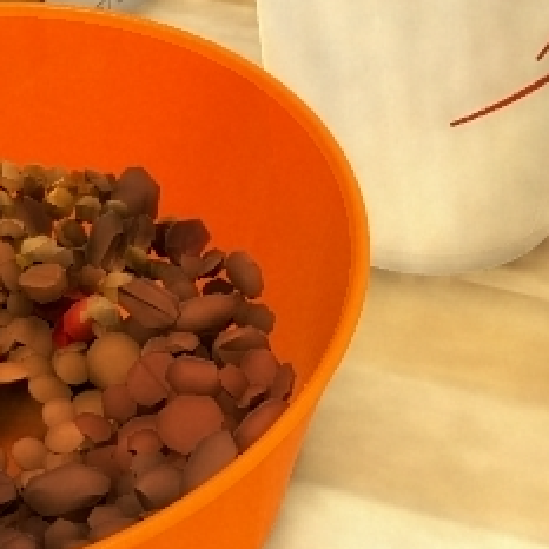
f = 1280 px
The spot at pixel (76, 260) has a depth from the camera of 8.3 inches.
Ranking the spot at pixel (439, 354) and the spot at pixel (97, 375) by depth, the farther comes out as the spot at pixel (439, 354).
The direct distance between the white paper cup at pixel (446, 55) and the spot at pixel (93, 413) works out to 3.0 inches.
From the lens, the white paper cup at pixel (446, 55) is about 7.8 inches away.
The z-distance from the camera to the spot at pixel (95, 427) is 7.4 inches.
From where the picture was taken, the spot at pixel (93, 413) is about 7.5 inches away.
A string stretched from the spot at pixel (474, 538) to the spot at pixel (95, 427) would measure 2.3 inches.
